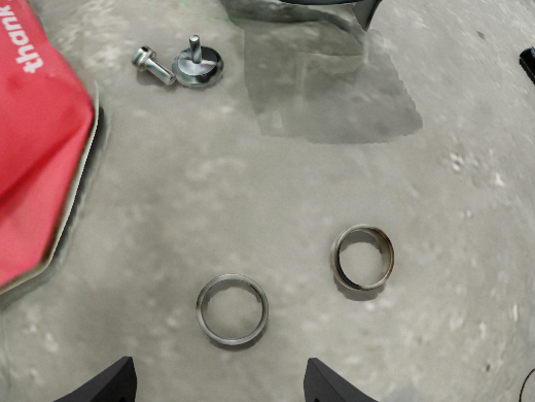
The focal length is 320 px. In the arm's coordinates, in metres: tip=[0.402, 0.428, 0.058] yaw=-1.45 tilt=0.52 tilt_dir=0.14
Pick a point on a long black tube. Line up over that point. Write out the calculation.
Long black tube: at (531, 64)
Going straight down, the gripper lands at: (222, 347)
Gap right in the picture ≈ 0.308 m
Gap up in the picture ≈ 0.219 m
Picture right, in the arm's axes = (cos(yaw), sin(yaw)) = (cos(-1.45), sin(-1.45)) = (0.121, -0.993)
Picture up, in the arm's axes = (-sin(yaw), cos(yaw)) = (0.993, 0.121)
Move = gap right * picture right + gap up * picture up = 0.308 * (0.121, -0.993) + 0.219 * (0.993, 0.121) = (0.255, -0.279) m
Goal = tip + move = (0.402, 0.428) + (0.255, -0.279) = (0.657, 0.149) m
Length of the move = sqrt(0.255^2 + (-0.279)^2) = 0.378 m
Lined up before the move (within 0.02 m)? 0.378 >= 0.02, so no
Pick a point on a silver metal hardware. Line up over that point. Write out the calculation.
Silver metal hardware: at (195, 58)
Going straight down, the gripper lands at: (222, 347)
Gap right in the picture ≈ -0.017 m
Gap up in the picture ≈ 0.161 m
Picture right, in the arm's axes = (cos(yaw), sin(yaw)) = (cos(-1.45), sin(-1.45)) = (0.121, -0.993)
Picture up, in the arm's axes = (-sin(yaw), cos(yaw)) = (0.993, 0.121)
Move = gap right * picture right + gap up * picture up = -0.017 * (0.121, -0.993) + 0.161 * (0.993, 0.121) = (0.158, 0.036) m
Goal = tip + move = (0.402, 0.428) + (0.158, 0.036) = (0.560, 0.464) m
Length of the move = sqrt(0.158^2 + 0.036^2) = 0.162 m
Lined up before the move (within 0.02 m)? 0.162 >= 0.02, so no
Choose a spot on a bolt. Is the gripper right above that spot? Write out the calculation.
Bolt: at (144, 53)
Going straight down, the gripper lands at: (222, 347)
Gap right in the picture ≈ -0.048 m
Gap up in the picture ≈ 0.164 m
Picture right, in the arm's axes = (cos(yaw), sin(yaw)) = (cos(-1.45), sin(-1.45)) = (0.121, -0.993)
Picture up, in the arm's axes = (-sin(yaw), cos(yaw)) = (0.993, 0.121)
Move = gap right * picture right + gap up * picture up = -0.048 * (0.121, -0.993) + 0.164 * (0.993, 0.121) = (0.157, 0.068) m
Goal = tip + move = (0.402, 0.428) + (0.157, 0.068) = (0.559, 0.496) m
Length of the move = sqrt(0.157^2 + 0.068^2) = 0.171 m
Lined up (within 0.02 m)? 0.171 >= 0.02, so no
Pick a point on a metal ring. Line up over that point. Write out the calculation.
Metal ring: at (383, 277)
Going straight down, the gripper lands at: (222, 347)
Gap right in the picture ≈ 0.082 m
Gap up in the picture ≈ 0.032 m
Picture right, in the arm's axes = (cos(yaw), sin(yaw)) = (cos(-1.45), sin(-1.45)) = (0.121, -0.993)
Picture up, in the arm's axes = (-sin(yaw), cos(yaw)) = (0.993, 0.121)
Move = gap right * picture right + gap up * picture up = 0.082 * (0.121, -0.993) + 0.032 * (0.993, 0.121) = (0.042, -0.078) m
Goal = tip + move = (0.402, 0.428) + (0.042, -0.078) = (0.444, 0.350) m
Length of the move = sqrt(0.042^2 + (-0.078)^2) = 0.089 m
Lined up before the move (within 0.02 m)? 0.089 >= 0.02, so no
